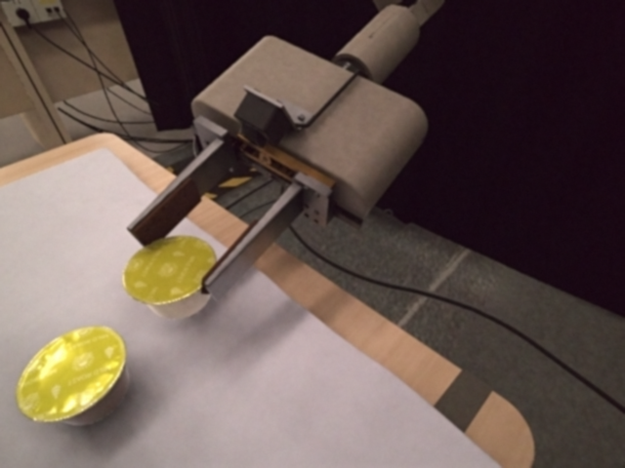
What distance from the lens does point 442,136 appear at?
1054 mm

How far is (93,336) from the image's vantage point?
20.4 centimetres

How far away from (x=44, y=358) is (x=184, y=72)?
1.312 meters

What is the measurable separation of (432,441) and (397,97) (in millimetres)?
213

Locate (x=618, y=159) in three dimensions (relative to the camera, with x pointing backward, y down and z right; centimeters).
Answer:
(-84.5, -17.5, 71.9)

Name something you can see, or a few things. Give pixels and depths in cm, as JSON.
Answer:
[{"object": "coffee capsule", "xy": [67, 373], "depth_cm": 18.7}, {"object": "white capsule", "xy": [172, 266], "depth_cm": 21.0}]

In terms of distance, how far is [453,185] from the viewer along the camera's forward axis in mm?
1120

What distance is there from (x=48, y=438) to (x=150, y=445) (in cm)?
5.9

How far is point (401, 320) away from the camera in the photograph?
0.997 meters

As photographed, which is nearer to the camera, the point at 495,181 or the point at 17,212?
the point at 17,212

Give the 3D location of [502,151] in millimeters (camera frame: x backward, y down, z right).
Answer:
(-958, -220, 506)

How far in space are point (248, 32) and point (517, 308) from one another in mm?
1241

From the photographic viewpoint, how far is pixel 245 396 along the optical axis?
0.701ft

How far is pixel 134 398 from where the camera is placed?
214 millimetres

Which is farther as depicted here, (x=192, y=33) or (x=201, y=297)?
(x=192, y=33)

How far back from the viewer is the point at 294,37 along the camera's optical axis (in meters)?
1.141

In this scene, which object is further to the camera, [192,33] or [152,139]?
[152,139]

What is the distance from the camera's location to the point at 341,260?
1168 millimetres
